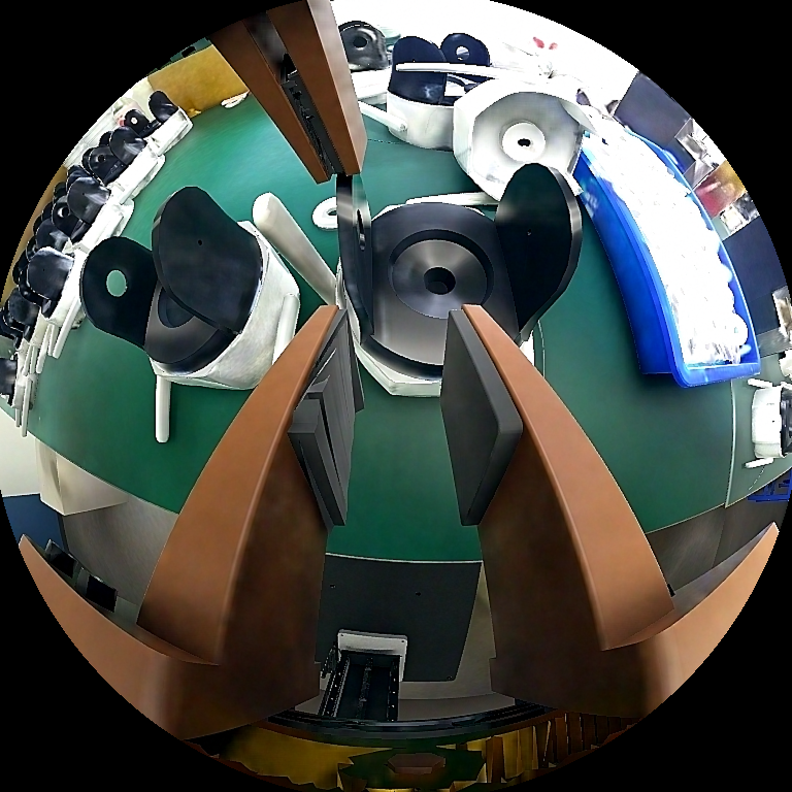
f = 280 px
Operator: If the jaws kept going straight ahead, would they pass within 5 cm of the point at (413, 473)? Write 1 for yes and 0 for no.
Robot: 0
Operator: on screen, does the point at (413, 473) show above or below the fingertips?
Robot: Below
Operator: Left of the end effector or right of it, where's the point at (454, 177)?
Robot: Right
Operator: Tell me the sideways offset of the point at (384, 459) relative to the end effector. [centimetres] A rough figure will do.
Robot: Left by 1 cm
